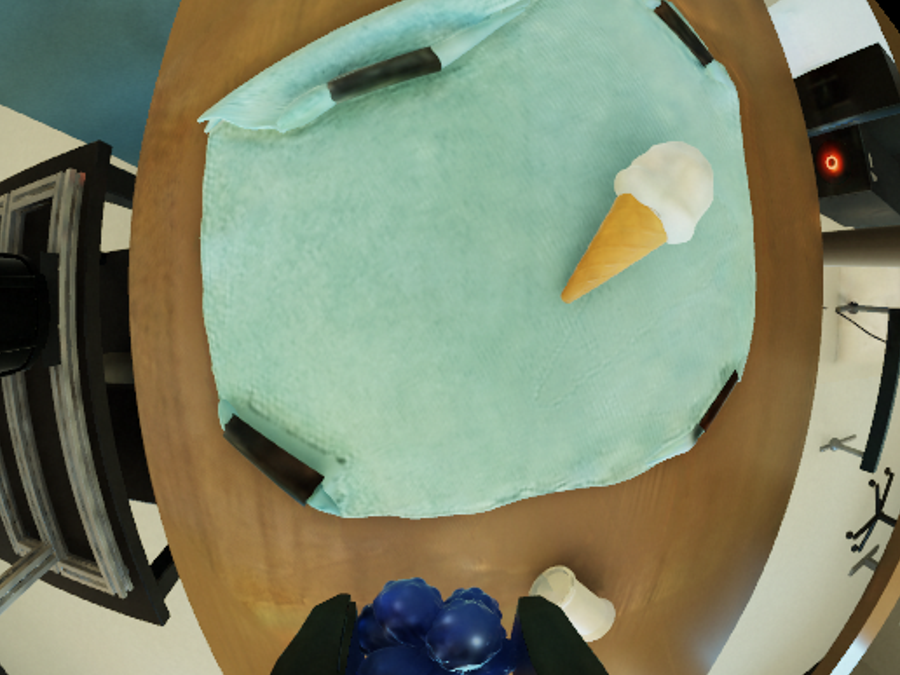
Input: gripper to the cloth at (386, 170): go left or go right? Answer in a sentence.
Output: For the cloth, it's left.
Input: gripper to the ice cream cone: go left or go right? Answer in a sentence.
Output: For the ice cream cone, it's right.
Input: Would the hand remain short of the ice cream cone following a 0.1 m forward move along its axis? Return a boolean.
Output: false
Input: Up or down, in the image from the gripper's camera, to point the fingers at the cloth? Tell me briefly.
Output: Looks like up.
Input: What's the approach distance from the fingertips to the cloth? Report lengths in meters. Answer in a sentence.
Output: The cloth is 0.077 m ahead.
